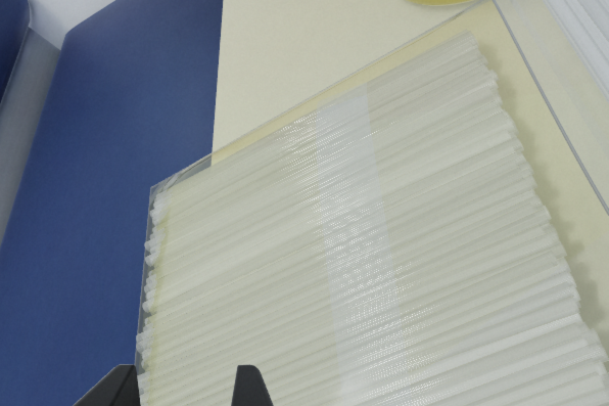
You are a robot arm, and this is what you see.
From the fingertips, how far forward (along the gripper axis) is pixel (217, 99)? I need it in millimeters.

389

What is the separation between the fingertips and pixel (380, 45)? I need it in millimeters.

352

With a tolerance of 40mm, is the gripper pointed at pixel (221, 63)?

Nope

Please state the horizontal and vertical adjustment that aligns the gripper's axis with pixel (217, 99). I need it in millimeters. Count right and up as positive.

(-27, -103)

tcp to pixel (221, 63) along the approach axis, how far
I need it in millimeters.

425

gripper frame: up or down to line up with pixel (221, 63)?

down

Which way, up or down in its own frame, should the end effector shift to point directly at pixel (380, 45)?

down

